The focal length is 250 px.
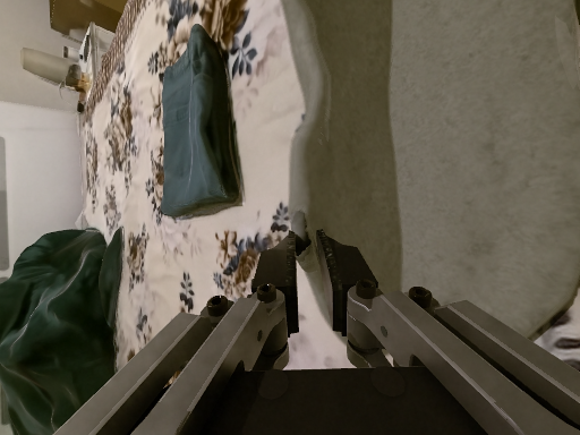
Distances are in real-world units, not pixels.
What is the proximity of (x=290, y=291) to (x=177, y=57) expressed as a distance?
27.42 inches

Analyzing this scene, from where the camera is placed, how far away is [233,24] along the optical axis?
0.43m

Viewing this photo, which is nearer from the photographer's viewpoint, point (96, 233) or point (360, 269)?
point (360, 269)

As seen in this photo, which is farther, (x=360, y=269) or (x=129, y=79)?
(x=129, y=79)

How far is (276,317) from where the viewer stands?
0.07 metres

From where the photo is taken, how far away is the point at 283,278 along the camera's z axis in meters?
0.08

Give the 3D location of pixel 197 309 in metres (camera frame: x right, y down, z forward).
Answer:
(-0.204, 0.204, 0.545)

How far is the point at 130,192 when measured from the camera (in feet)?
2.84

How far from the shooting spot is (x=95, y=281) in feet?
3.08

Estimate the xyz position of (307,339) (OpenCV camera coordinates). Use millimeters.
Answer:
(24, 166, 336)

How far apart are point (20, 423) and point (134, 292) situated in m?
1.07

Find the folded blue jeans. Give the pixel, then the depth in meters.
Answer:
(194, 168), 0.433 meters

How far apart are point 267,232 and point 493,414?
35.9 centimetres

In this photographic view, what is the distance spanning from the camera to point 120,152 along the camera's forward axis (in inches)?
37.69

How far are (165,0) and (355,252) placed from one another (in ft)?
2.65

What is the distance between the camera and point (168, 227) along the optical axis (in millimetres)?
622

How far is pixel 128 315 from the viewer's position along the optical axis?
0.85m

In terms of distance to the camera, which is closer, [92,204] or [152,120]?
[152,120]
